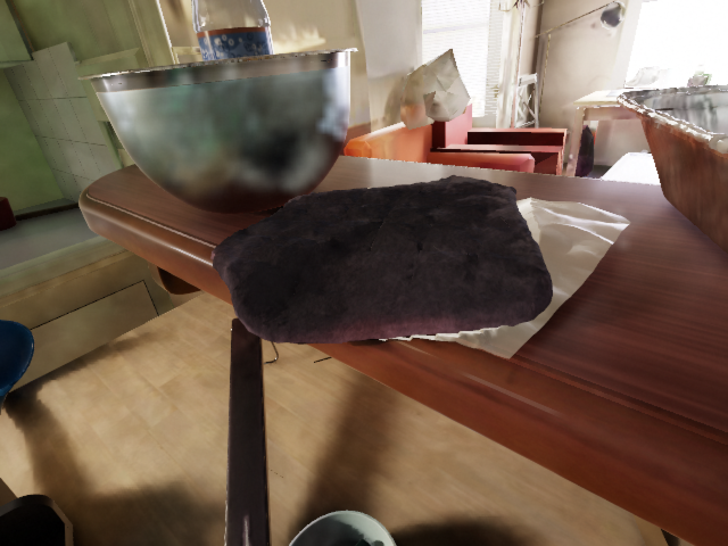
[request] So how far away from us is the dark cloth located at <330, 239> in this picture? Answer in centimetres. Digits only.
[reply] 22.9
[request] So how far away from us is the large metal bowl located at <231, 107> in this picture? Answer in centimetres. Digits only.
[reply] 25.1
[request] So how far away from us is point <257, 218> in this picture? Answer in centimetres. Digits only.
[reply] 32.3
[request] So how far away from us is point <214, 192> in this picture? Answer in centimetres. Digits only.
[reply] 29.4
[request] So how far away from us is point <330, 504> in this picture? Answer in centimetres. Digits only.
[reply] 26.9
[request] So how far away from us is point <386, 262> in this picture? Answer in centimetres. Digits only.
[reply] 21.1
